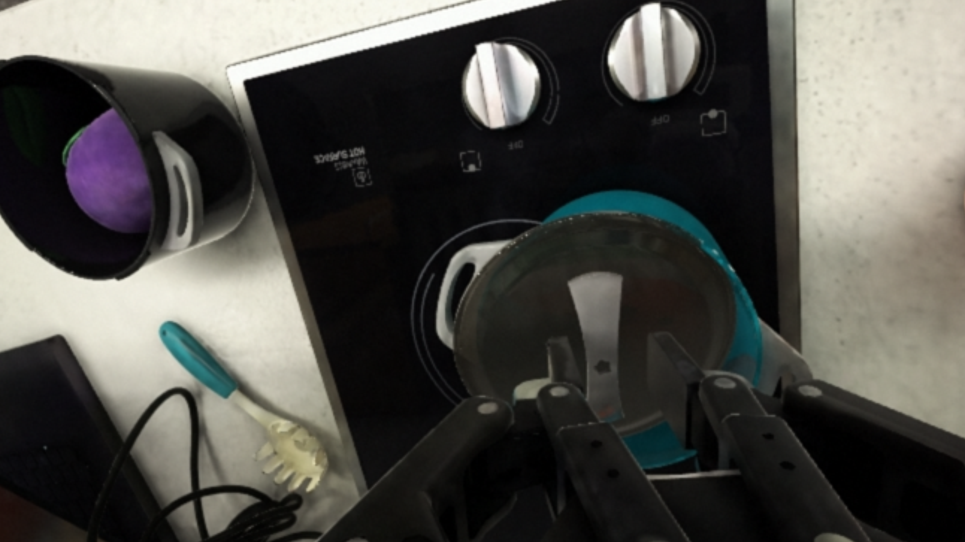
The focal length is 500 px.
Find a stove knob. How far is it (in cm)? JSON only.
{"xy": [666, 61], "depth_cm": 22.9}
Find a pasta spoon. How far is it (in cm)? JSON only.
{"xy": [299, 453], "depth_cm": 38.3}
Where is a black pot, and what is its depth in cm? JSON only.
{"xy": [21, 112], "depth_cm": 27.4}
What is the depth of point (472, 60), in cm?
25.3
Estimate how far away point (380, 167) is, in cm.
29.1
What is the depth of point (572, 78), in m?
0.250
